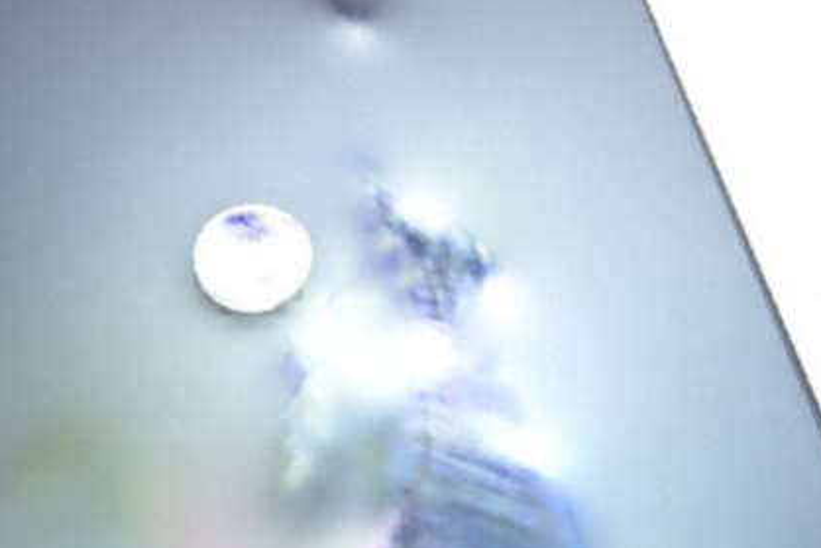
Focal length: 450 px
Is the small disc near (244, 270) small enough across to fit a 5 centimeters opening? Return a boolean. True
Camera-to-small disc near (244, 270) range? Approx. 7.8 centimeters
